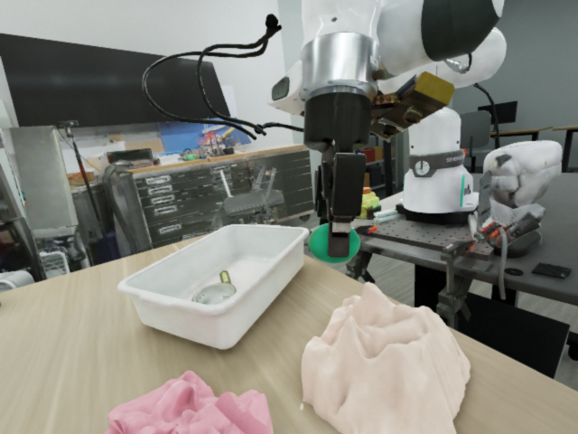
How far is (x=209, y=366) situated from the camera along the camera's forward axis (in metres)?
0.411

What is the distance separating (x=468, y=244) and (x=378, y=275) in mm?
1535

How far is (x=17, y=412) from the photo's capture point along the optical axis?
0.372m

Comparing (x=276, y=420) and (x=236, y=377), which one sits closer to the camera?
(x=276, y=420)

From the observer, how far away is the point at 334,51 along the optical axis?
26.0 cm

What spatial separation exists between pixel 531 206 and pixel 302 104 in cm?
41.1

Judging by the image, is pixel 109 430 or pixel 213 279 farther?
pixel 213 279

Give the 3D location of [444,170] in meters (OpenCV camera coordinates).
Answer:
(0.366, -0.109, 0.625)

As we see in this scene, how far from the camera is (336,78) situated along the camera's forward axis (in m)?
0.262

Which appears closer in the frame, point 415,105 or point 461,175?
point 415,105

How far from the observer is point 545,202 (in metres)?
0.766

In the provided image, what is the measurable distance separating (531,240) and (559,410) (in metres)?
0.317

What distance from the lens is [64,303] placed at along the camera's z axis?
649mm

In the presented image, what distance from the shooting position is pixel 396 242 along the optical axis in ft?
2.081

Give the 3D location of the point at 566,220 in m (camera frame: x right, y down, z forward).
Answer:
(0.650, 0.007, 0.623)

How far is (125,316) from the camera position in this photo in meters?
0.568

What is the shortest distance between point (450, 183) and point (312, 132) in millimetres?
494
